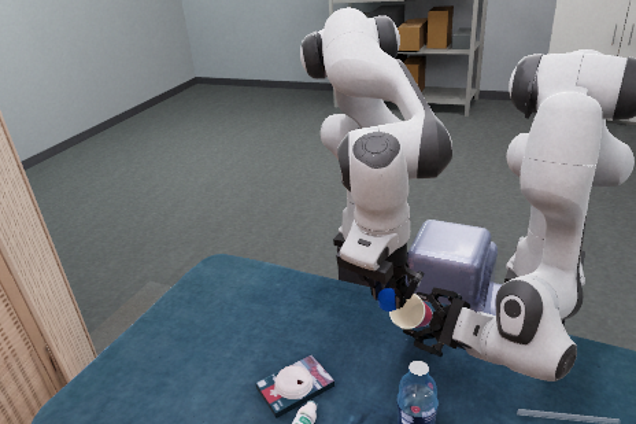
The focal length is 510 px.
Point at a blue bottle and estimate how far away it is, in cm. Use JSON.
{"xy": [424, 401], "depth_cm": 88.9}
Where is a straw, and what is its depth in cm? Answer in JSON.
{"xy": [576, 417], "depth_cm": 98.7}
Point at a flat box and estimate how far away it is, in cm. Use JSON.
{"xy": [278, 402], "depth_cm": 107.8}
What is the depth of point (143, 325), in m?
1.36
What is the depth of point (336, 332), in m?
1.26
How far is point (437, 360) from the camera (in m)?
1.16
